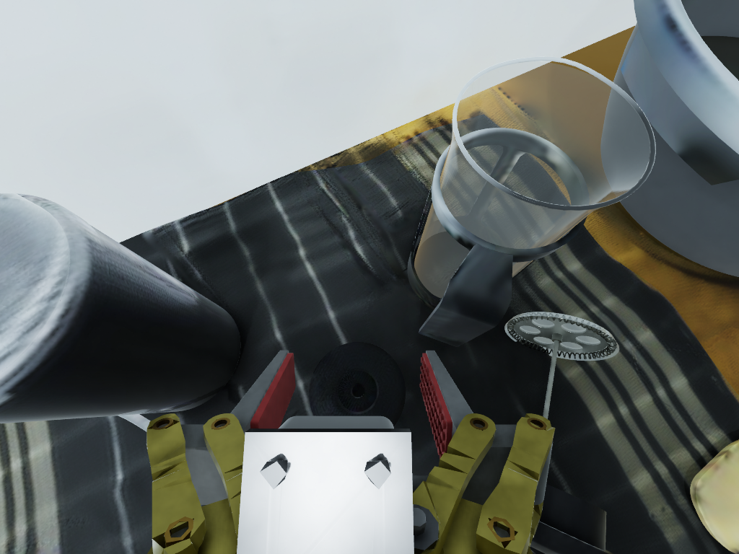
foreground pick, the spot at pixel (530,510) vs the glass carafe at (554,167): The spot at pixel (530,510)
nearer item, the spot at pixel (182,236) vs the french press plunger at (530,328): The french press plunger at (530,328)
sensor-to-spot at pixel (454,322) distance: 16 cm
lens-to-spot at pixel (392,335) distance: 23 cm
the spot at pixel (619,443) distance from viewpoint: 20 cm
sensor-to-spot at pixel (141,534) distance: 19 cm
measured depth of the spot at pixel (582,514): 14 cm
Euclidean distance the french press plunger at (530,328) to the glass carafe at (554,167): 10 cm
